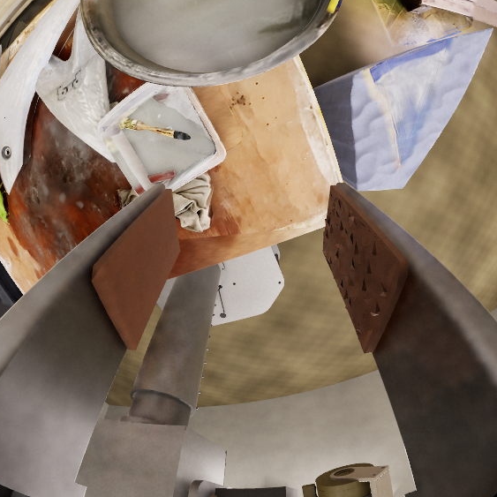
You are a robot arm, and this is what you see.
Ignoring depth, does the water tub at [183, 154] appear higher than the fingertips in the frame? Yes.
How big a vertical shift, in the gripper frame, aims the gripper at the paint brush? 31 millimetres up.
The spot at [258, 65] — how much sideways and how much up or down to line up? 6 millimetres to the right, 83 millimetres up.
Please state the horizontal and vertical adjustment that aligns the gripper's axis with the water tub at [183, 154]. 119 millimetres to the left, 36 millimetres down.
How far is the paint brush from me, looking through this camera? Approx. 400 millimetres.
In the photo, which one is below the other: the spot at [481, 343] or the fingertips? The spot at [481, 343].
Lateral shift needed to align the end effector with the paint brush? 220 millimetres to the left.
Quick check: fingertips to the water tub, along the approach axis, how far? Approx. 354 millimetres.
